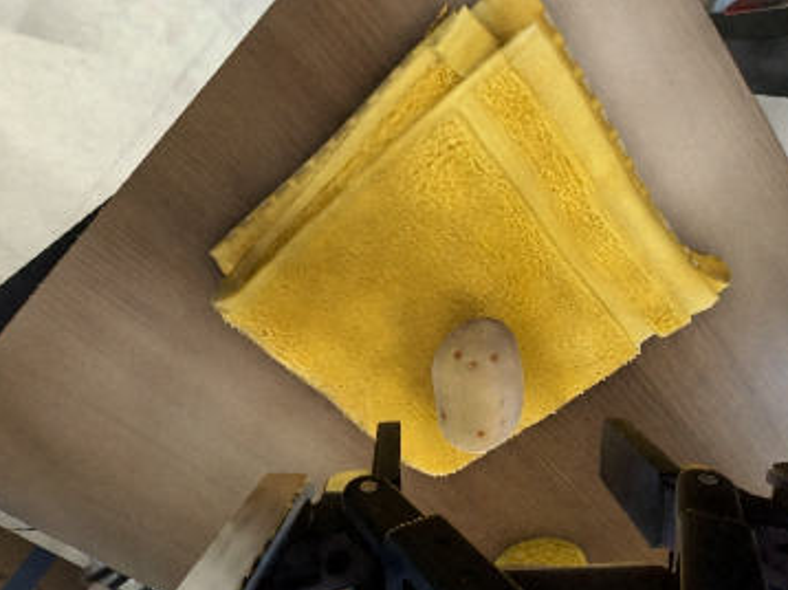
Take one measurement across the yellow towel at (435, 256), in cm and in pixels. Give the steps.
True span ≈ 17.0 cm
Edge pixels: (281, 363), (616, 131)
Span in the image = √((616 − 281)² + (363 − 131)²) = 407 px
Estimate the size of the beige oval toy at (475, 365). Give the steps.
True span ≈ 5.6 cm
Edge pixels: (470, 319), (487, 451)
Span in the image = √((487 − 470)² + (451 − 319)²) = 133 px
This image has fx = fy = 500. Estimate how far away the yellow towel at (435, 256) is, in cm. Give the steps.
Depth = focal length × true span / span in the image = 500 × 17.0 / 407 = 20.9 cm
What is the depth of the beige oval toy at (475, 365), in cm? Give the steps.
Depth = focal length × true span / span in the image = 500 × 5.6 / 133 = 21.1 cm
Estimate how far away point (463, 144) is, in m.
0.193
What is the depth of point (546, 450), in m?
0.295
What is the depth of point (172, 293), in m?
0.242
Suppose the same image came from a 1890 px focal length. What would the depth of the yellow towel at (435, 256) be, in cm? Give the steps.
Depth = focal length × true span / span in the image = 1890 × 17.0 / 407 = 78.9 cm
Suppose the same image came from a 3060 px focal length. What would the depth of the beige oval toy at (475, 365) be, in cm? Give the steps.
Depth = focal length × true span / span in the image = 3060 × 5.6 / 133 = 128.8 cm
